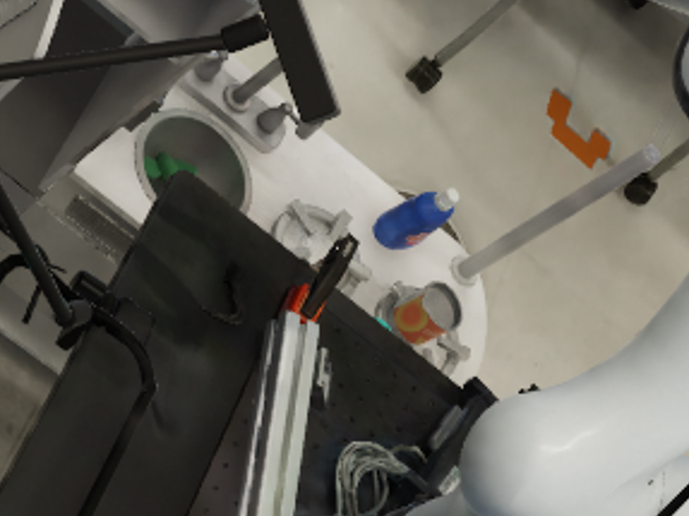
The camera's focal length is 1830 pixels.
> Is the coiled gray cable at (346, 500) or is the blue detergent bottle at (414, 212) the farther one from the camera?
The blue detergent bottle.
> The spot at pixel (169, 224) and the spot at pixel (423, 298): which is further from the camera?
The spot at pixel (423, 298).
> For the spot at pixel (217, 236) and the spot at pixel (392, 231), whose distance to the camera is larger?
The spot at pixel (392, 231).
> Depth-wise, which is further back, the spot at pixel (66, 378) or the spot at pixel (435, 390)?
The spot at pixel (435, 390).
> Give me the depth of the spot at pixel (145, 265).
1.7m.
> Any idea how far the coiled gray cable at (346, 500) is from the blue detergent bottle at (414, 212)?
0.7m.
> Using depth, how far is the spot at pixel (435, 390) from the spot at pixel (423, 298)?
0.4m.
